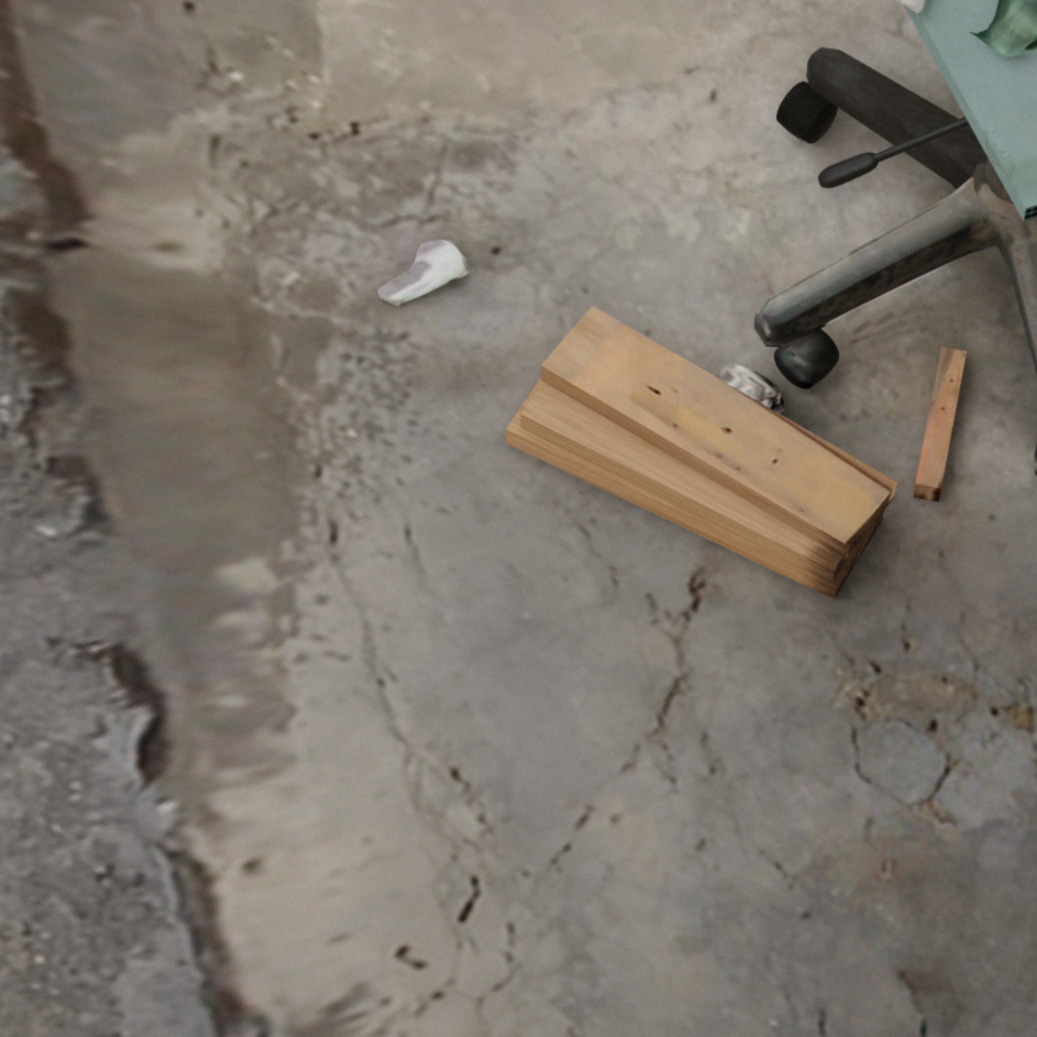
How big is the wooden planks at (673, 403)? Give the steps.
True span ~ 36.9 cm
Edges: (563, 339), (874, 522)
Span in pixels = sqrt((874 - 563)**2 + (522 - 339)**2) = 361 px
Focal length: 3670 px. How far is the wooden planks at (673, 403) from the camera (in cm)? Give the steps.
Depth = focal length * true span / span in pixels = 3670 * 36.9 / 361 = 375.1 cm
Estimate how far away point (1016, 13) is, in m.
3.472
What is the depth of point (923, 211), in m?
3.709
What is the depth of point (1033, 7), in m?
3.475
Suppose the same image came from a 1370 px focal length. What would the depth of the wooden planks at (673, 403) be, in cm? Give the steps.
Depth = focal length * true span / span in pixels = 1370 * 36.9 / 361 = 140.0 cm
